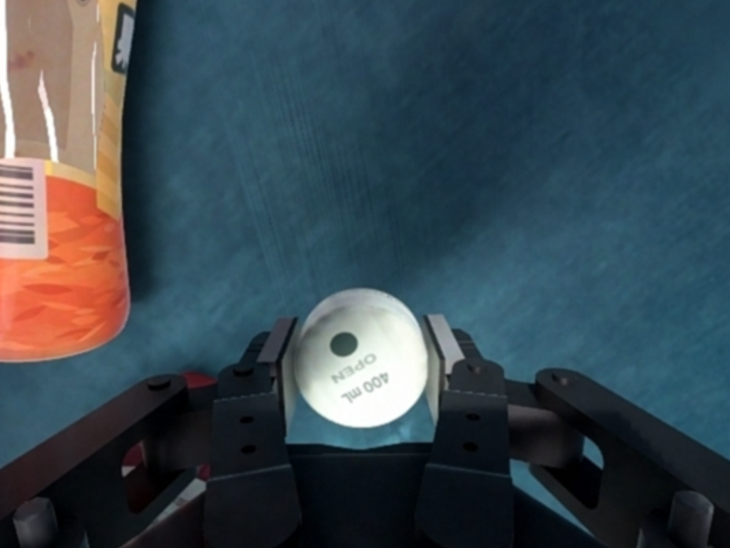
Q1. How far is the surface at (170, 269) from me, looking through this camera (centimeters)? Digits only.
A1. 22.2

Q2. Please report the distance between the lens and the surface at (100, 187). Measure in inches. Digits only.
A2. 6.8

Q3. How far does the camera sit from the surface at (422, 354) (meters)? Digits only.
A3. 0.142

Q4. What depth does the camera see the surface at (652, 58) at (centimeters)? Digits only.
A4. 20.0

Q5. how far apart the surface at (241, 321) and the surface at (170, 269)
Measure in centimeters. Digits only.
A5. 4.1

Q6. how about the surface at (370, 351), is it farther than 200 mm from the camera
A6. No.

